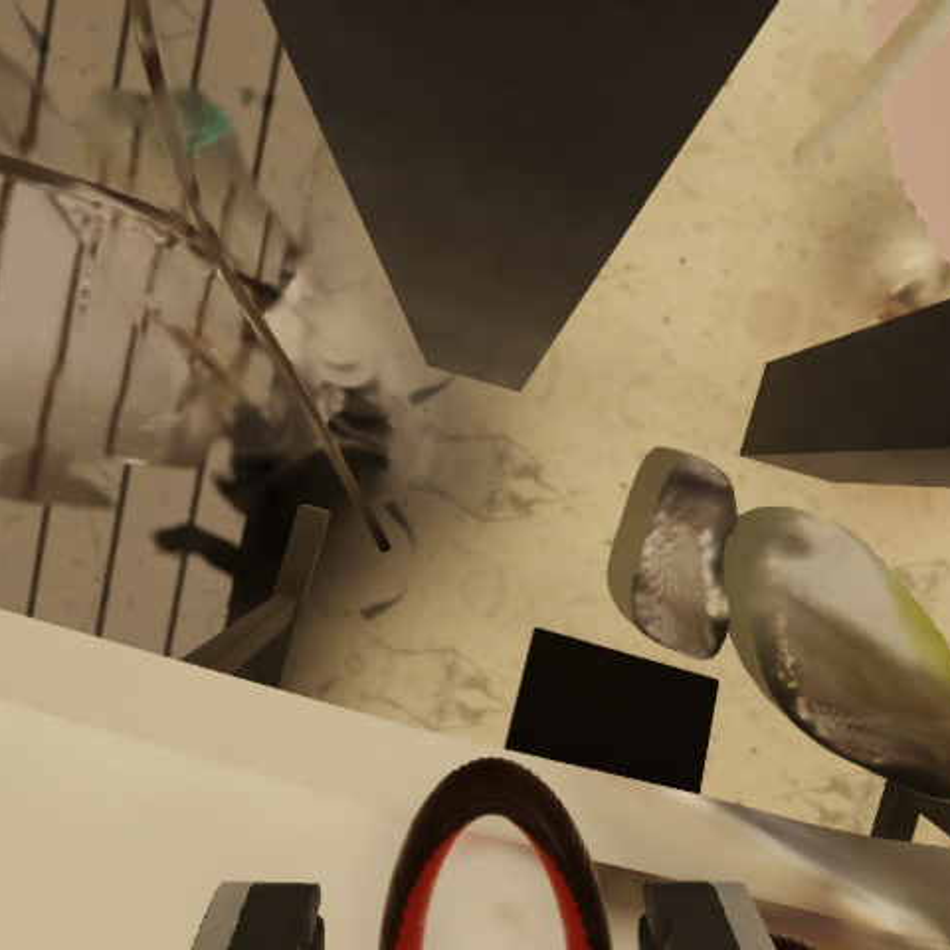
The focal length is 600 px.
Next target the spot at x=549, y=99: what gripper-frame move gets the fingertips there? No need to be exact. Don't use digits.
Right by two centimetres, then up by fifteen centimetres, then forward by fifteen centimetres
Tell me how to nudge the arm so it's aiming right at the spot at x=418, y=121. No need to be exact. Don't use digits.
Left by two centimetres, then up by fifteen centimetres
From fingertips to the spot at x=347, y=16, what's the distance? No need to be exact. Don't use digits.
Twenty-three centimetres
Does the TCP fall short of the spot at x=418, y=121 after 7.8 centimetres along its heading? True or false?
True
